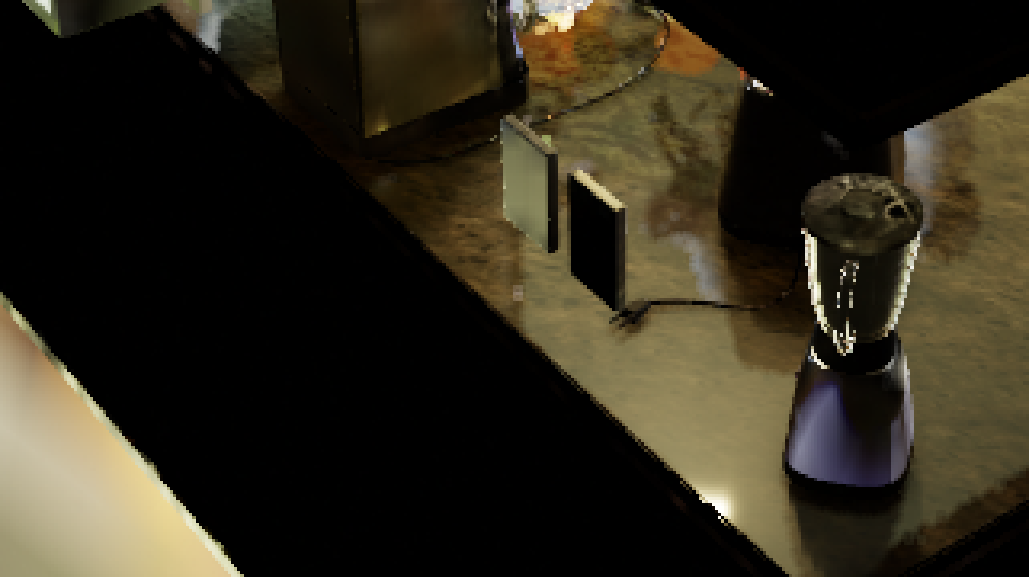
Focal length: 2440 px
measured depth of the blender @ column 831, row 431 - 7.2 feet
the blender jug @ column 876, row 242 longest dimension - 0.5 feet
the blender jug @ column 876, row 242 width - 0.3 feet
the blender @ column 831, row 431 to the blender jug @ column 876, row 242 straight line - 0.7 feet
